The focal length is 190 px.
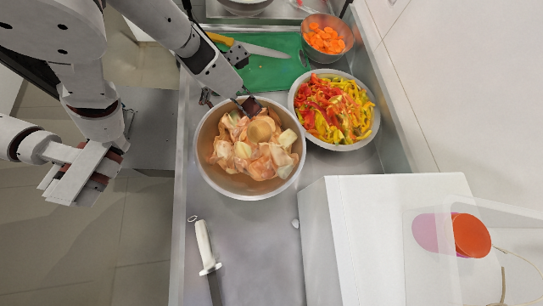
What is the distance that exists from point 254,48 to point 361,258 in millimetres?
816

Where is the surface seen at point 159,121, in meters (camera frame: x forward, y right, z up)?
(1.197, -0.701, 0.194)

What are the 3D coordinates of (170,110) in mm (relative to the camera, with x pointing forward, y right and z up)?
(1232, -650, 271)

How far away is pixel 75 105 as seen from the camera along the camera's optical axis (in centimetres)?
20.4

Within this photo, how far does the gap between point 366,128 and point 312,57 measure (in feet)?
1.232

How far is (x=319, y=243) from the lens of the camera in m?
0.410

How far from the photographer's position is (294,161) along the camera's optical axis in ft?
1.808

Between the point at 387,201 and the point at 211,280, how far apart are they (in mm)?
463

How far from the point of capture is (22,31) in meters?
0.088

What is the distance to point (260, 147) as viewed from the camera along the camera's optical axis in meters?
0.540

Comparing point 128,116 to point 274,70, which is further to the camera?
point 128,116

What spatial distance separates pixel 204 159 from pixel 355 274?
0.437 meters

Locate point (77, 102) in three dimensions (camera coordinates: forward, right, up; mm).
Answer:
(201, -204, 53)

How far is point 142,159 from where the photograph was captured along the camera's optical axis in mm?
1105

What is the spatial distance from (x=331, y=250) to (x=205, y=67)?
35.6cm

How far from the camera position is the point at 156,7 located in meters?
0.160

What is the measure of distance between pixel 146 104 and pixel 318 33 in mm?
1106

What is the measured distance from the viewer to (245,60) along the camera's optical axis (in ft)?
0.979

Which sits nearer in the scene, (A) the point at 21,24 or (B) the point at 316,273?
(A) the point at 21,24

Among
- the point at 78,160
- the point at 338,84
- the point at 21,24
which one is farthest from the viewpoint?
the point at 338,84

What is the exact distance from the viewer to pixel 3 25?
0.274 ft

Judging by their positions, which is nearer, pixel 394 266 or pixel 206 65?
pixel 206 65

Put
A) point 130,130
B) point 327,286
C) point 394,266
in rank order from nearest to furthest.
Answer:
point 394,266 < point 327,286 < point 130,130
